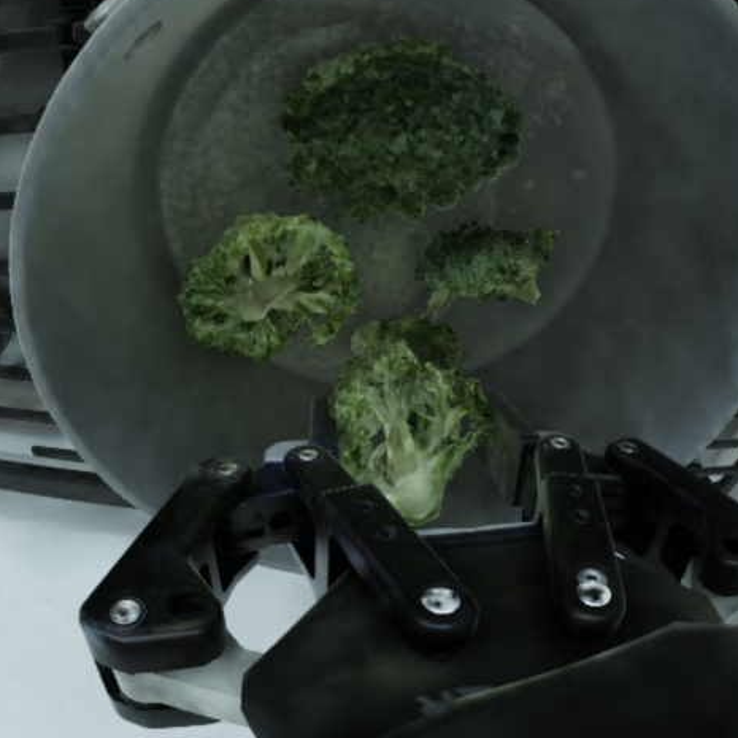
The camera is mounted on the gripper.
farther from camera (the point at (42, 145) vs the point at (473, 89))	point at (473, 89)
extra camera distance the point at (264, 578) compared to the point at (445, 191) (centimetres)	22
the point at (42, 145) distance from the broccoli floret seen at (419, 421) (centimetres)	13
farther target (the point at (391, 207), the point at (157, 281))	point at (157, 281)
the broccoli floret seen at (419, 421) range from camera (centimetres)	16
